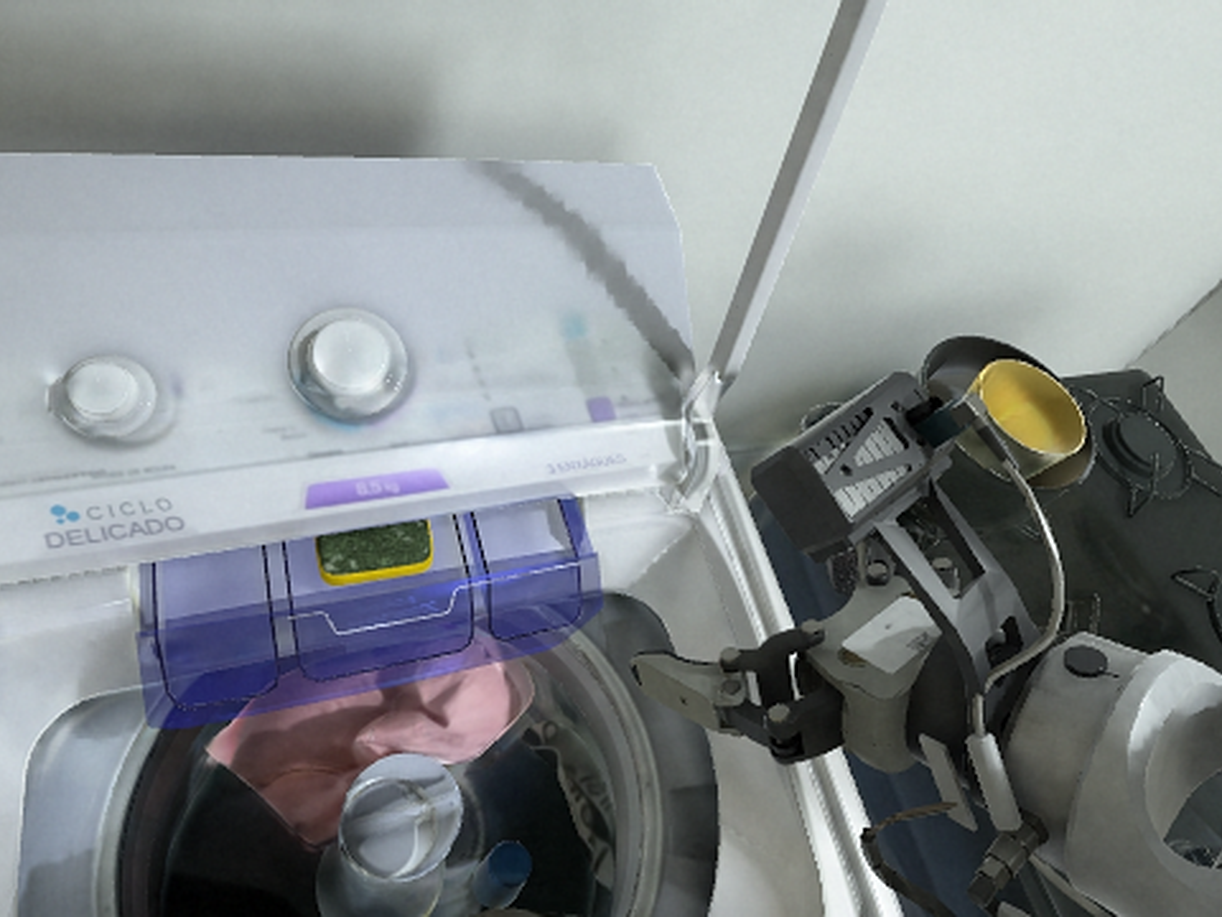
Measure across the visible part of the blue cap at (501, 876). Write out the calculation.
True size ≈ 6.4 cm
Opposite edges: (478, 900), (526, 852)
Apparent size = √((526 − 478)² + (900 − 852)²) = 68 px
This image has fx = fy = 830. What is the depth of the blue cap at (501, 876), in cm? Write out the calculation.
Distance from the camera = focal length × true size / apparent size = 830 × 6.4 / 68 = 78.1 cm
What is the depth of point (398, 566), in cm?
54.5
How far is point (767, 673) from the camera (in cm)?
32.2
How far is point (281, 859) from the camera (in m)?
0.766
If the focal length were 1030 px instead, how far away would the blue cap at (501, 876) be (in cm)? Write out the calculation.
Distance from the camera = focal length × true size / apparent size = 1030 × 6.4 / 68 = 96.9 cm
